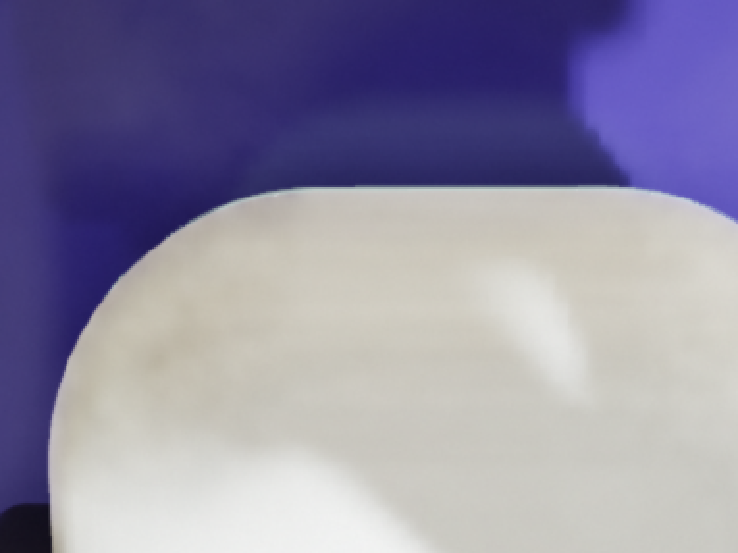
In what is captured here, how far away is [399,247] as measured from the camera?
6.1 centimetres

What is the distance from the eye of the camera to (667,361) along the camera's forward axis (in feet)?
0.189

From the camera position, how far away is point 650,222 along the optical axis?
0.202ft

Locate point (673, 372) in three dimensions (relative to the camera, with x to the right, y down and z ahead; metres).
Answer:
(0.014, 0.004, 0.058)

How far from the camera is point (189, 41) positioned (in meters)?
0.093

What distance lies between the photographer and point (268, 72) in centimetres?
9.3

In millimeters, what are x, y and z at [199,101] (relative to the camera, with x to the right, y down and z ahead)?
(-13, -13, 94)

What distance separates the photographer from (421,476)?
0.059 metres

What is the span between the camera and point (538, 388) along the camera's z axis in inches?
2.28

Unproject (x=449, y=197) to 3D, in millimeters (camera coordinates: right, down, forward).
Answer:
(4, -4, 65)

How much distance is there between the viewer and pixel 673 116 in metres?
0.092

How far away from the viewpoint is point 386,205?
6.4cm
